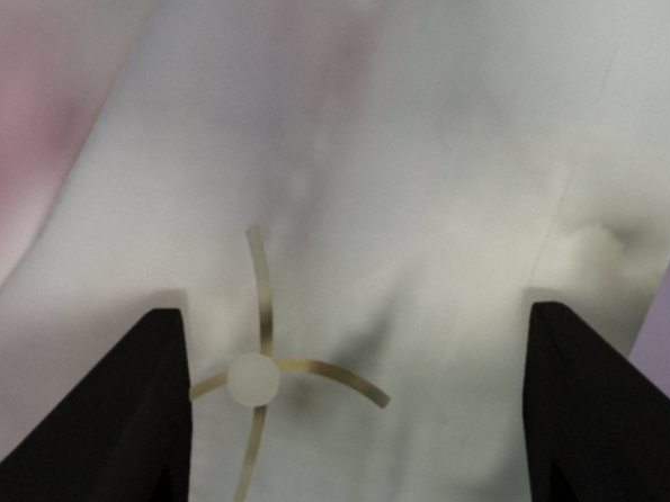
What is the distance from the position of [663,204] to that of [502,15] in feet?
0.082

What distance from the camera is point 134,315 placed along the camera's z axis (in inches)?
4.67

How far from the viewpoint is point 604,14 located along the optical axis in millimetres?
108

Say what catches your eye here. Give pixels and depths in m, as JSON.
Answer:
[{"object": "small off-white disc", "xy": [249, 375], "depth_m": 0.110}]

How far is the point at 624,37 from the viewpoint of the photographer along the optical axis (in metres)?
0.108

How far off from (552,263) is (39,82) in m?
0.051

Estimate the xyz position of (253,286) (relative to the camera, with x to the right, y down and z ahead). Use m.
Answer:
(-0.008, 0.003, 0.117)

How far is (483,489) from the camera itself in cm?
12.2

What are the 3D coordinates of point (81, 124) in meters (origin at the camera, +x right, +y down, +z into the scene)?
(-0.023, -0.011, 0.107)

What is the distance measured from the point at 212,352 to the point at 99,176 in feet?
0.069

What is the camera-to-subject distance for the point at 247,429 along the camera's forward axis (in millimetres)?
123

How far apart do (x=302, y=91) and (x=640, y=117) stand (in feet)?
0.104

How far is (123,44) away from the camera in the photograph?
10.6 cm

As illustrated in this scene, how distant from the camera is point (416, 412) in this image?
120mm

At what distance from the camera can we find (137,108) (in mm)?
112
